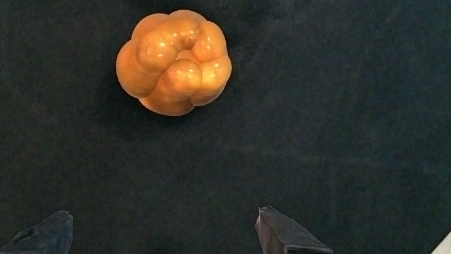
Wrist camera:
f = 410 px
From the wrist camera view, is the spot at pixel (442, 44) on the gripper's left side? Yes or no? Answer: no
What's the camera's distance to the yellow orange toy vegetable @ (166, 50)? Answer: 150 millimetres
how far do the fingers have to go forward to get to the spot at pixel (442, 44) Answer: 92 millimetres
